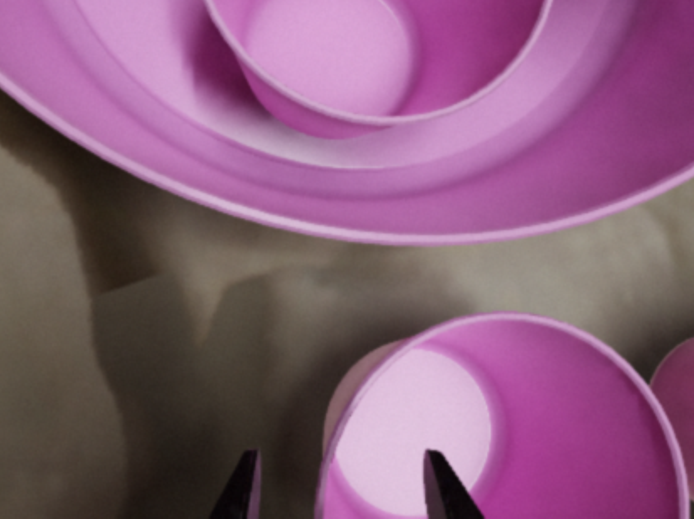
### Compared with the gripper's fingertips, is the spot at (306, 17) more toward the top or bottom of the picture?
top

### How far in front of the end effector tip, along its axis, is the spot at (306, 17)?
around 0.140 meters

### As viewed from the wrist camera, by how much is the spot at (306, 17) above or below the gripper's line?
up: 0.045 meters

